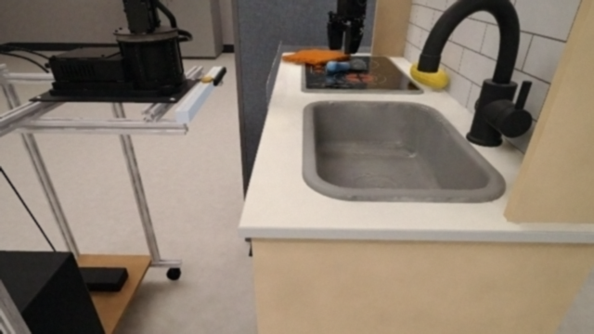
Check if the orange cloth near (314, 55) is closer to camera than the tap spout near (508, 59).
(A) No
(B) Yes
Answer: (A)
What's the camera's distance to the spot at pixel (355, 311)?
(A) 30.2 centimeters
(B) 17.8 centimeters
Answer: (A)
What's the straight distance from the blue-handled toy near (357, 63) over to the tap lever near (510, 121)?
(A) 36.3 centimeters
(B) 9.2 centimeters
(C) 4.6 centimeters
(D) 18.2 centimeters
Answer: (A)
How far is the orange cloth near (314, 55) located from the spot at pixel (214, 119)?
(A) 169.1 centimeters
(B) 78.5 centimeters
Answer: (A)
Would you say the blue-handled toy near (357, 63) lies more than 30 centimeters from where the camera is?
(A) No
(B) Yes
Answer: (B)
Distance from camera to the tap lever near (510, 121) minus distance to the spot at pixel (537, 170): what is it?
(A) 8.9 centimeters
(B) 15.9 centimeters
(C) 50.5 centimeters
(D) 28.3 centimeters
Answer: (A)
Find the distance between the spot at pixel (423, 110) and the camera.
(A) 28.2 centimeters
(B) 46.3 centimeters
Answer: (B)
